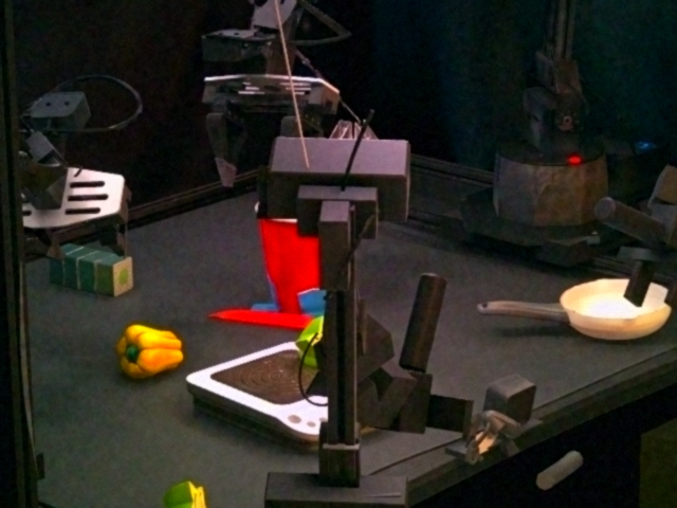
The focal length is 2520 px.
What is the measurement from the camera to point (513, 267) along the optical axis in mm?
2840

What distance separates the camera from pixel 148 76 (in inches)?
117.79

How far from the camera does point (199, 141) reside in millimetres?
3078

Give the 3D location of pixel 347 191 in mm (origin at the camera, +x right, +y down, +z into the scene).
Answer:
(6, -44, 1755)

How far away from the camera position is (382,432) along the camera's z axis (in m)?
2.377

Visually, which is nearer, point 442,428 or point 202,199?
point 442,428

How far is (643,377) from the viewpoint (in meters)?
2.521

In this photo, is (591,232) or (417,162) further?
(417,162)

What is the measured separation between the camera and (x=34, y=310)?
271.9 centimetres

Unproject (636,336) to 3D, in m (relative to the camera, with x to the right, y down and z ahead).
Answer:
(0.306, 0.084, 2.594)

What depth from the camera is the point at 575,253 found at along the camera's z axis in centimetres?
278.8

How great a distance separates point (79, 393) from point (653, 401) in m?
0.908

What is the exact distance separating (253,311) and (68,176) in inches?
12.02

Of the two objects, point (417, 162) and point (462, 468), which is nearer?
point (462, 468)

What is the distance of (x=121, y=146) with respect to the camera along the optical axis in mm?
2981

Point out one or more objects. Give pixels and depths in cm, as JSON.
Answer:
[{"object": "white pan", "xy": [614, 316], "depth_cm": 266.7}, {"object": "green block", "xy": [87, 280], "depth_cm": 276.8}]

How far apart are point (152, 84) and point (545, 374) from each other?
721mm

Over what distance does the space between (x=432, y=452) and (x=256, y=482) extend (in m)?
0.174
